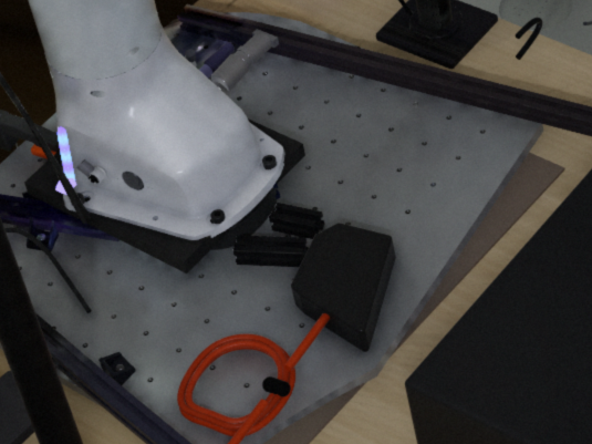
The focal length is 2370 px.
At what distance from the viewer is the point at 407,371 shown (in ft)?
6.878

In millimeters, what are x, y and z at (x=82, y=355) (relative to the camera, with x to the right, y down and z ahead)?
(-192, 120, 2129)

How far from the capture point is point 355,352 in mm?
2103

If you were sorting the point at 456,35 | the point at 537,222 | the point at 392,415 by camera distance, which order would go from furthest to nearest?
the point at 456,35, the point at 537,222, the point at 392,415

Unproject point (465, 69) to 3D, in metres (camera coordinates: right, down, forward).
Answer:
(0.169, -0.152, 2.357)

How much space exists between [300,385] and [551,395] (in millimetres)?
257

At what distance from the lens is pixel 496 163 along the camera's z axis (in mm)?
2232

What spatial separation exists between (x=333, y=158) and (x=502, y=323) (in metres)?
0.342

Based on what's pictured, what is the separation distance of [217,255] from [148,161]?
0.116 metres

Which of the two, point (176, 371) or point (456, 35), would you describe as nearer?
point (176, 371)

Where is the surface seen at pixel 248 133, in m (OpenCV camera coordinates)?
(-0.044, -0.082, 2.206)

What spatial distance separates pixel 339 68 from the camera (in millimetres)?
2349

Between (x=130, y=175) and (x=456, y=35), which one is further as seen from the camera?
(x=456, y=35)

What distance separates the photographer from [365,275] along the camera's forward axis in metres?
2.123

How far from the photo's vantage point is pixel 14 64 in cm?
302.5

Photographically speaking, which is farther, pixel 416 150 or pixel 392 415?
pixel 416 150

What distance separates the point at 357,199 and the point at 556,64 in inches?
10.41

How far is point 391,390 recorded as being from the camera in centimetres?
208.5

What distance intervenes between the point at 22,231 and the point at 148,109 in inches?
6.93

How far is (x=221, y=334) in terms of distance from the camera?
214.5 cm

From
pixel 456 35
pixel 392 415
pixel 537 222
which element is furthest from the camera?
pixel 456 35

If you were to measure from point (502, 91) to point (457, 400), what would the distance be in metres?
0.430

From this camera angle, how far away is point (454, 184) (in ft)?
7.293
